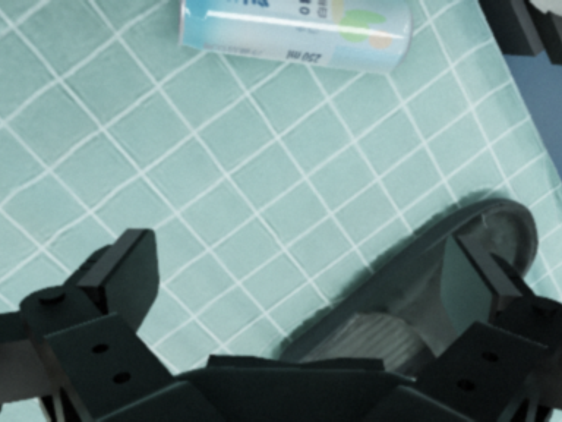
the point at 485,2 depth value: 407 mm
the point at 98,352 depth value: 81 mm
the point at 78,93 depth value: 334 mm
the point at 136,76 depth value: 338 mm
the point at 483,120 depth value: 404 mm
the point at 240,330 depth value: 421 mm
